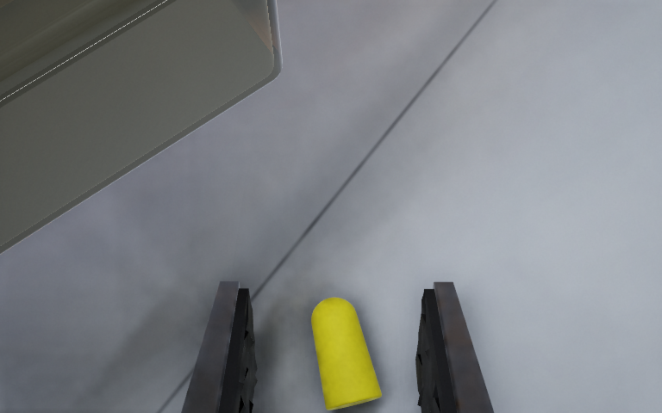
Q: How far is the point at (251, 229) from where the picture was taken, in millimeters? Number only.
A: 174
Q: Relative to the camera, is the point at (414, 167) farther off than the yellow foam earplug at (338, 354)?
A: Yes
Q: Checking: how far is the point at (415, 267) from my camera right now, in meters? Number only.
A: 0.171
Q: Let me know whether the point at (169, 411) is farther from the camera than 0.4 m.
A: No
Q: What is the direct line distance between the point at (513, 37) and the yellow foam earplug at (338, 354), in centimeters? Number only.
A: 9.6
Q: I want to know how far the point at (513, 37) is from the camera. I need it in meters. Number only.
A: 0.187
